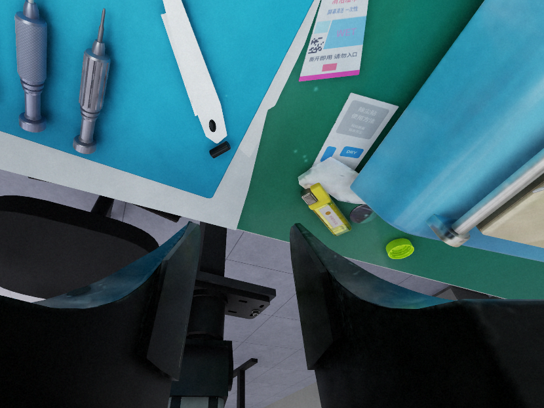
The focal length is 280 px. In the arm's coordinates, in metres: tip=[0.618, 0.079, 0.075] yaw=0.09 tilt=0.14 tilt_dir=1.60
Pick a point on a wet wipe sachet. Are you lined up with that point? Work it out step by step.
Wet wipe sachet: at (337, 14)
Where the gripper would land: (243, 110)
Gap right in the picture ≈ 0.062 m
Gap up in the picture ≈ 0.069 m
Picture right, in the arm's axes = (cos(yaw), sin(yaw)) = (cos(0.09), sin(0.09)) = (0.996, 0.090)
Picture up, in the arm's axes = (-sin(yaw), cos(yaw)) = (-0.090, 0.996)
Move = gap right × picture right + gap up × picture up = 0.062 × (0.996, 0.090) + 0.069 × (-0.090, 0.996) = (0.056, 0.074) m
New position = tip + move = (0.618, 0.079) + (0.056, 0.074) = (0.674, 0.153) m
Distance to move = √(0.056² + 0.074²) = 0.093 m
Lined up (within 0.02 m)? 0.093 ≥ 0.02, so no
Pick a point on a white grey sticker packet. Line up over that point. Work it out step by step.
White grey sticker packet: at (356, 121)
Where the gripper would land: (243, 110)
Gap right in the picture ≈ 0.097 m
Gap up in the picture ≈ -0.009 m
Picture right, in the arm's axes = (cos(yaw), sin(yaw)) = (cos(0.09), sin(0.09)) = (0.996, 0.090)
Picture up, in the arm's axes = (-sin(yaw), cos(yaw)) = (-0.090, 0.996)
Move = gap right × picture right + gap up × picture up = 0.097 × (0.996, 0.090) + (-0.009) × (-0.090, 0.996) = (0.097, 0.000) m
New position = tip + move = (0.618, 0.079) + (0.097, 0.000) = (0.715, 0.079) m
Distance to move = √(0.097² + 0.000²) = 0.097 m
Already lined up (within 0.02 m)? 0.097 ≥ 0.02, so no
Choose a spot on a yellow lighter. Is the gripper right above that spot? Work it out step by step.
Yellow lighter: at (331, 220)
Where the gripper would land: (243, 110)
Gap right in the picture ≈ 0.098 m
Gap up in the picture ≈ -0.125 m
Picture right, in the arm's axes = (cos(yaw), sin(yaw)) = (cos(0.09), sin(0.09)) = (0.996, 0.090)
Picture up, in the arm's axes = (-sin(yaw), cos(yaw)) = (-0.090, 0.996)
Move = gap right × picture right + gap up × picture up = 0.098 × (0.996, 0.090) + (-0.125) × (-0.090, 0.996) = (0.109, -0.116) m
New position = tip + move = (0.618, 0.079) + (0.109, -0.116) = (0.727, -0.037) m
Distance to move = √(0.109² + (-0.116)²) = 0.159 m
Lined up (within 0.02 m)? 0.159 ≥ 0.02, so no
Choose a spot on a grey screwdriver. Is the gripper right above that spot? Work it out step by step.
Grey screwdriver: at (97, 86)
Where the gripper would land: (243, 110)
Gap right in the picture ≈ -0.104 m
Gap up in the picture ≈ 0.023 m
Picture right, in the arm's axes = (cos(yaw), sin(yaw)) = (cos(0.09), sin(0.09)) = (0.996, 0.090)
Picture up, in the arm's axes = (-sin(yaw), cos(yaw)) = (-0.090, 0.996)
Move = gap right × picture right + gap up × picture up = -0.104 × (0.996, 0.090) + 0.023 × (-0.090, 0.996) = (-0.106, 0.014) m
New position = tip + move = (0.618, 0.079) + (-0.106, 0.014) = (0.512, 0.093) m
Distance to move = √((-0.106)² + 0.014²) = 0.107 m
Lined up (within 0.02 m)? 0.107 ≥ 0.02, so no
